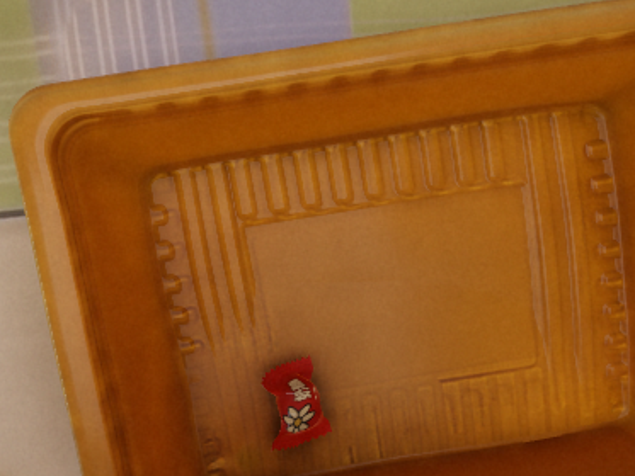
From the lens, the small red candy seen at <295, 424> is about 24.0 centimetres away.
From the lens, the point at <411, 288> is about 26.2 centimetres away.
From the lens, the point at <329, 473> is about 26.2 centimetres away.
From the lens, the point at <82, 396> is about 19.1 centimetres away.
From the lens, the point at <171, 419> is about 23.9 centimetres away.
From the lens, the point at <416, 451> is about 26.5 centimetres away.
